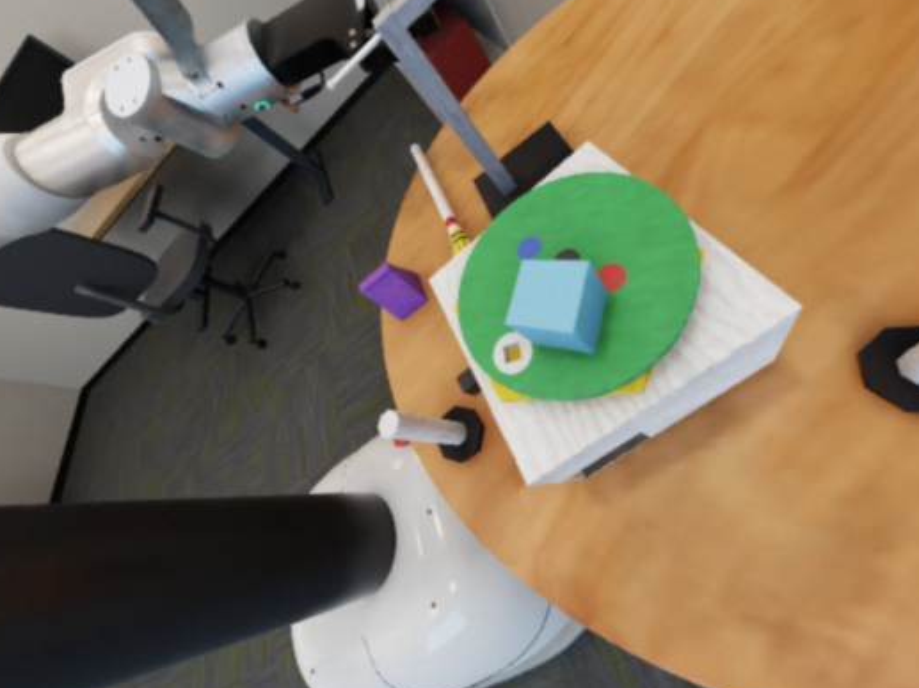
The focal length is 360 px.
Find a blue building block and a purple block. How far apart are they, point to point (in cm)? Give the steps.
Blue building block: at (571, 299), depth ≈ 13.5 cm
Purple block: at (406, 283), depth ≈ 33.4 cm
Difference across the image ≈ 11.0 cm
Depth difference = 33.4 − 13.5 = 19.9 cm
Total distance = √(difference across the image² + depth difference²) = √(11.0² + 19.9²) = 22.7 cm
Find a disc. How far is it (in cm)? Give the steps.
Pixel: (585, 228)
Opposite edges: (490, 376), (670, 197)
Apparent size = √((670 − 490)² + (376 − 197)²) = 254 px
Physical size ≈ 11.6 cm
Distance = focal length × physical size / apparent size = 360 × 11.6 / 254 = 16.4 cm
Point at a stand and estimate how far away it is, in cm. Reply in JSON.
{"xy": [498, 192], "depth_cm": 33.8}
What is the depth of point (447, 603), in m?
0.567
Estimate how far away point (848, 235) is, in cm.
20.1
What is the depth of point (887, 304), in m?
0.183
